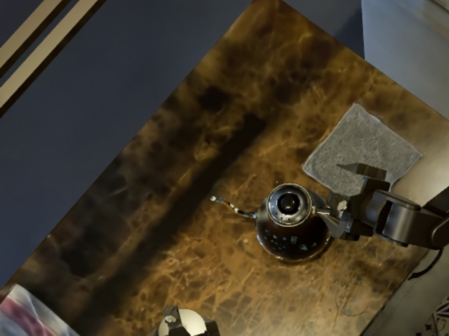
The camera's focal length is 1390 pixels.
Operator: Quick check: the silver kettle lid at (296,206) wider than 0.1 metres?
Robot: No
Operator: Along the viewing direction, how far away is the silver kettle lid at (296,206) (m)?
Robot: 2.73 metres
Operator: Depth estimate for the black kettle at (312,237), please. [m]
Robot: 2.79 metres
